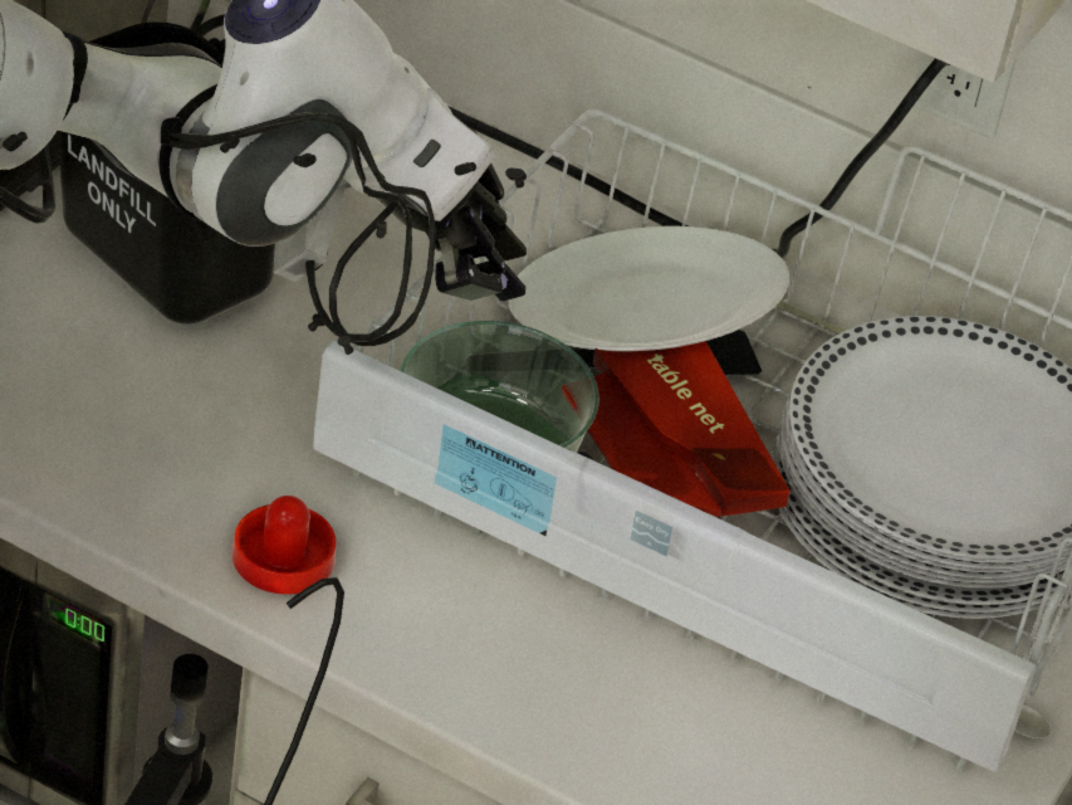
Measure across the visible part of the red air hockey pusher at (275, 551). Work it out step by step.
Physical size ≈ 7.6 cm
Edges: (237, 571), (329, 523)
Size in pixels = √((329 - 237)² + (571 - 523)²) = 104 px
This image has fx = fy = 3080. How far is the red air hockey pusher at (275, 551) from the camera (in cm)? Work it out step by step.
Depth = focal length × physical size / size in pixels = 3080 × 7.6 / 104 = 225.1 cm
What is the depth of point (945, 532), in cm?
227.2
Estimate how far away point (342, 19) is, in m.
2.037
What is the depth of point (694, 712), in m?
2.192
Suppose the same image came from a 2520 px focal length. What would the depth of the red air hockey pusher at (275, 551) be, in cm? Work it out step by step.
Depth = focal length × physical size / size in pixels = 2520 × 7.6 / 104 = 184.2 cm
